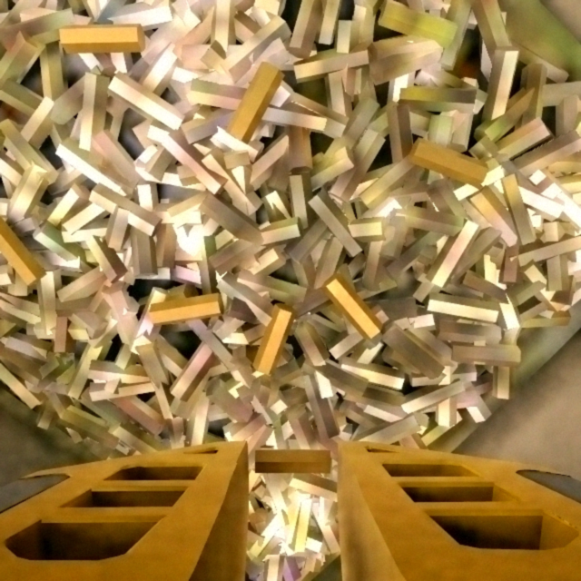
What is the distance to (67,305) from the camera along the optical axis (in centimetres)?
9.5

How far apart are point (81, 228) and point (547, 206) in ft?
0.281

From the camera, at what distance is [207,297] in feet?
0.303

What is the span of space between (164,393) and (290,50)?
0.069 meters

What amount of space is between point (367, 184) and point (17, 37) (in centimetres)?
6.6

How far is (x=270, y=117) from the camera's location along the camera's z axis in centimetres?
8.7

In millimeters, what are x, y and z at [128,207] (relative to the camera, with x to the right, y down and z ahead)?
(-30, -15, 92)

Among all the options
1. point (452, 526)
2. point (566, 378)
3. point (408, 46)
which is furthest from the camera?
point (566, 378)

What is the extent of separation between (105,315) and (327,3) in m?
0.068

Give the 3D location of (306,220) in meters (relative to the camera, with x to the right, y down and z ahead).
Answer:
(0.003, -0.013, 0.092)

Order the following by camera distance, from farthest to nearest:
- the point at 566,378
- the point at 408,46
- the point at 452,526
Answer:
1. the point at 566,378
2. the point at 408,46
3. the point at 452,526

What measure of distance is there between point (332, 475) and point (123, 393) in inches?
1.88

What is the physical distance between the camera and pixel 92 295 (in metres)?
0.097

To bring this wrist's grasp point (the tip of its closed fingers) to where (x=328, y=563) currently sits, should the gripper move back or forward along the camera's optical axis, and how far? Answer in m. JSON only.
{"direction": "forward", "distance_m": 0.038}

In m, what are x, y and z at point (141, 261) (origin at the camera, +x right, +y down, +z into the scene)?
(-0.027, -0.005, 0.093)

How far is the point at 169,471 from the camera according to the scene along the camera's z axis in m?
0.068

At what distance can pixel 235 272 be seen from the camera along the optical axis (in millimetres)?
97

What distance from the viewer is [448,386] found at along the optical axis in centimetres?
10.3

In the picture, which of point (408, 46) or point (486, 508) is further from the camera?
point (408, 46)

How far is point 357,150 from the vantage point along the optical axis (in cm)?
9.0

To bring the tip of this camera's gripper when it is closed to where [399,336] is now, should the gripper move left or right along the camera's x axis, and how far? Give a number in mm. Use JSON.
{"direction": "right", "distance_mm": 21}

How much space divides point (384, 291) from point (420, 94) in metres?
0.037

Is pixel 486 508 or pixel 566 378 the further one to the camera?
pixel 566 378

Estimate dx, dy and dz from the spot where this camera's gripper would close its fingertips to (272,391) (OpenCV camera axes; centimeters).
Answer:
(-0.4, -1.2, 0.6)

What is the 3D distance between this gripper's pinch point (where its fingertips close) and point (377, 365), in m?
0.026

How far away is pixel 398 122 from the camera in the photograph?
8.9 cm

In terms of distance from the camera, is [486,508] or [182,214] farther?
[182,214]
